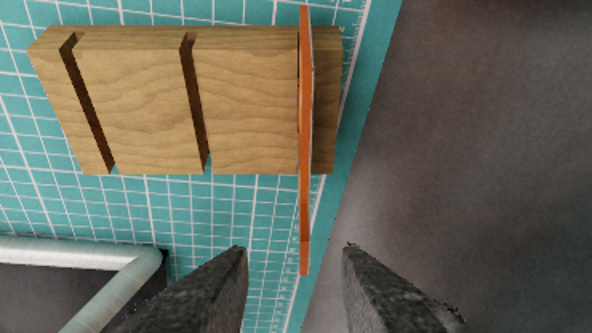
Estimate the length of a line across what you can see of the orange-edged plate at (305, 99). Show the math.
Physical span ~ 8.3 cm
Opposite edges: (304, 275), (307, 4)
Span in pixels = sqrt((307 - 304)**2 + (275 - 4)**2) = 271 px
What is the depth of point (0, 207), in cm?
19.8
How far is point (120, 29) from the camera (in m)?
0.134
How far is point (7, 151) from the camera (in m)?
0.174
